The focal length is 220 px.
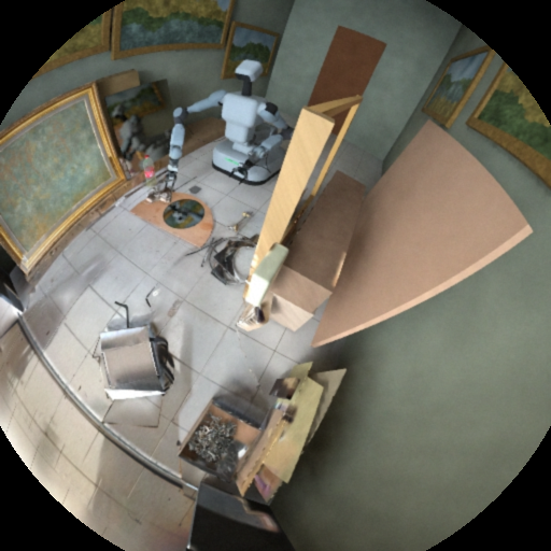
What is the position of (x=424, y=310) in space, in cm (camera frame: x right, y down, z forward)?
(57.9, 13.6, 69.4)

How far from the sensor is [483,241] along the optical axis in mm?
382

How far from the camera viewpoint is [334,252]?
3.023 feet

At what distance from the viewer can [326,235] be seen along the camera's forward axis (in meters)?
0.965

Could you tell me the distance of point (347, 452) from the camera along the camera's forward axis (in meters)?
0.596

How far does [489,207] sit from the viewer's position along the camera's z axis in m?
0.389

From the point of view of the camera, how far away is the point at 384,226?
115.9cm

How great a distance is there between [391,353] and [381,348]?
0.094 m

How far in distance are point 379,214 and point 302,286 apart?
3.021 feet

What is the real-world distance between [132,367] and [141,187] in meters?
1.461

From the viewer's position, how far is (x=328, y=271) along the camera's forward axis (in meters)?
0.858

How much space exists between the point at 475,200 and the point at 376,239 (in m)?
0.733

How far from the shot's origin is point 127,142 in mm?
1249

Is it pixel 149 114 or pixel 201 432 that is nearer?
pixel 201 432

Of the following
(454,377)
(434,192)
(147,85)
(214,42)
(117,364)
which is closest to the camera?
(454,377)

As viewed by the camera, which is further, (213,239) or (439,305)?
(213,239)

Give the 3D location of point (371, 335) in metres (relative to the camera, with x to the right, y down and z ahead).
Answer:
(0.496, 0.308, 1.011)
